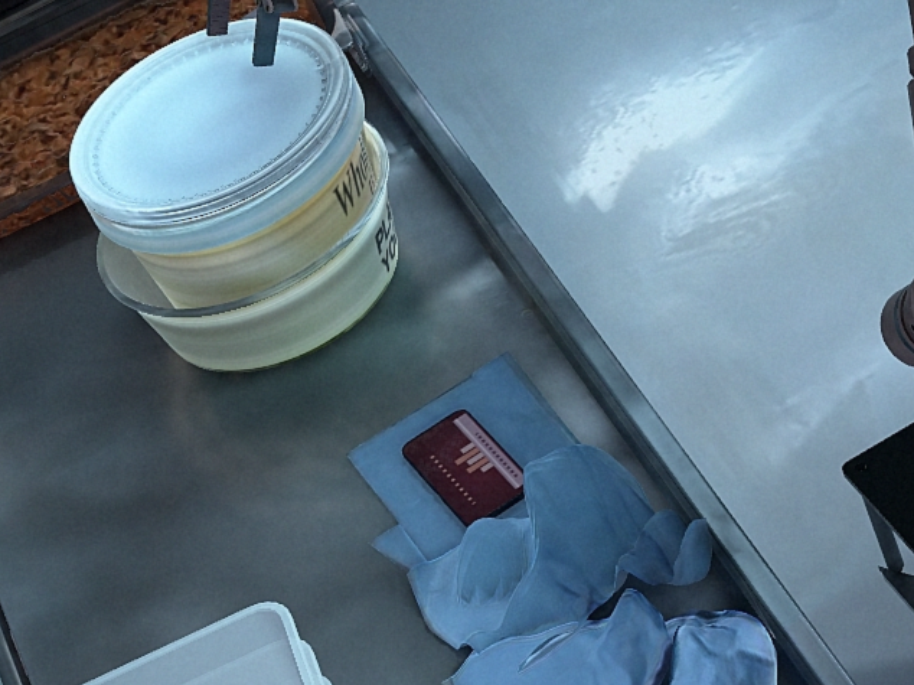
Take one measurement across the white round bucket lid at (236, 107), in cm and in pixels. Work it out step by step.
True size ≈ 28.4 cm
Endpoints: (76, 188), (344, 54)
Size in the image = √((344 − 76)² + (188 − 54)²) = 300 px
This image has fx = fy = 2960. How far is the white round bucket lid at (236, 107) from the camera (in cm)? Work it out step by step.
Distance = focal length × true size ÷ size in the image = 2960 × 28.4 ÷ 300 = 280.2 cm
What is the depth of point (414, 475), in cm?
268.3
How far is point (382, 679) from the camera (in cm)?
251.5
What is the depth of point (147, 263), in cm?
283.4
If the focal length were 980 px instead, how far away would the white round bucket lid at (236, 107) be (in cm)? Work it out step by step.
Distance = focal length × true size ÷ size in the image = 980 × 28.4 ÷ 300 = 92.8 cm
